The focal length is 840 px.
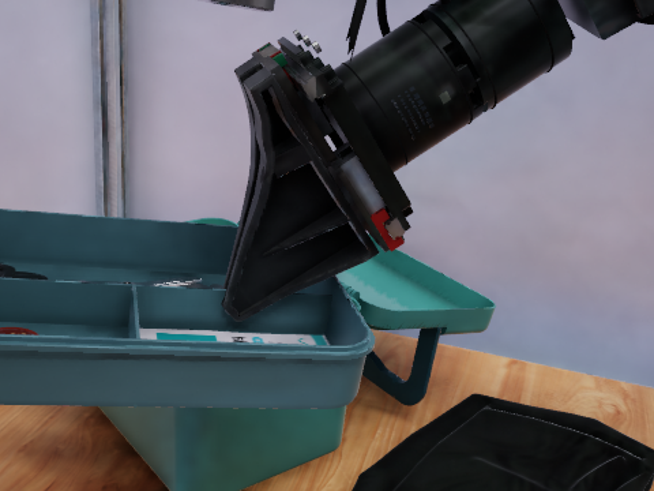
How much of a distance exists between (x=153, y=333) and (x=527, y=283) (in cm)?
54.7

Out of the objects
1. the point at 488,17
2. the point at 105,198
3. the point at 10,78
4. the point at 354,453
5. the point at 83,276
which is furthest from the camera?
the point at 105,198

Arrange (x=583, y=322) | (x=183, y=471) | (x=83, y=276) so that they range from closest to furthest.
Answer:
(x=83, y=276)
(x=183, y=471)
(x=583, y=322)

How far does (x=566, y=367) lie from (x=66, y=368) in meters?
0.665

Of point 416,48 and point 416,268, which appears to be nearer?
point 416,48

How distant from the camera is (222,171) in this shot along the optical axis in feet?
3.033

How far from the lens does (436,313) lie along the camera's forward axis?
0.680m

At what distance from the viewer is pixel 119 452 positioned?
65.2 centimetres

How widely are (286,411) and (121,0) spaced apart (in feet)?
1.624

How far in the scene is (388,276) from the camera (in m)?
0.830

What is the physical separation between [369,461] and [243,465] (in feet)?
0.365

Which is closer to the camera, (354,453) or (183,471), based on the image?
(183,471)

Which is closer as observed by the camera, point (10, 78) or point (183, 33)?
point (10, 78)

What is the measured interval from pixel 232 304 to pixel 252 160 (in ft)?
0.236

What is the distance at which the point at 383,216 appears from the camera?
15.27 inches

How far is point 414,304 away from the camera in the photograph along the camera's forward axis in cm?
76.1

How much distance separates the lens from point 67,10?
0.833 meters

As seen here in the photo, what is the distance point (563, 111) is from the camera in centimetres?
79.8

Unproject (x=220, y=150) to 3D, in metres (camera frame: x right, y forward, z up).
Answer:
(-0.116, 0.917, 0.103)

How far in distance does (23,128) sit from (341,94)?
1.740ft

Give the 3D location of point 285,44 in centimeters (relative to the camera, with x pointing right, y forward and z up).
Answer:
(-1.9, 38.9, 9.3)

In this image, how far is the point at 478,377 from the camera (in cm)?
79.5

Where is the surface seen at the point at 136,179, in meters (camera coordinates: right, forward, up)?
(-0.216, 0.960, 0.075)
